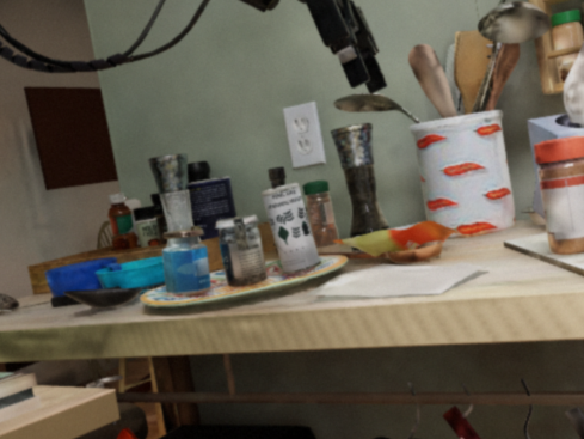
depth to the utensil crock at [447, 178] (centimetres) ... 103.1
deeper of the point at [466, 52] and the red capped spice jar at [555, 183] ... point at [466, 52]
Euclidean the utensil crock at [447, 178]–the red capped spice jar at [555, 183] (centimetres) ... 33.2
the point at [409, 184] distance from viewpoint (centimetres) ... 122.9
